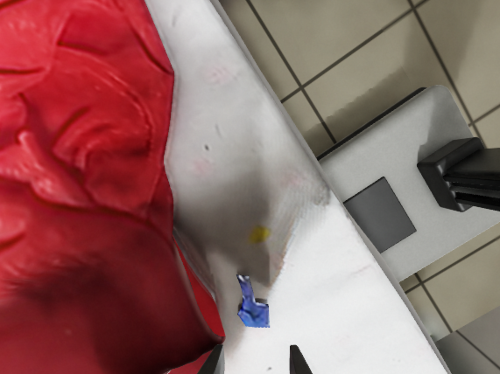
How should the TCP move, along its own three axes, to reach the spot at pixel (0, 185)?
[1] 10.5 centimeters to the right / 7.5 centimeters down / 1.5 centimeters forward [2] 10.5 centimeters to the left / 7.5 centimeters up / 1.5 centimeters forward [3] 10.5 centimeters to the right / 7.5 centimeters up / 1.5 centimeters forward [4] 10.5 centimeters to the left / 7.5 centimeters down / 1.5 centimeters forward
2

Fingertips to the small blue fabric scrap near (256, 317): how far?
[1] 1.3 centimeters [2] 2.6 centimeters
2

Estimate the left/right move needed to align the gripper with the spot at pixel (113, 125).
[1] 6.4 centimeters to the right [2] 6.4 centimeters to the left
2

Would the jaws have to travel up or down in the wrist-cam image to be aimed directly at the spot at pixel (113, 125)?
[1] down [2] up
2

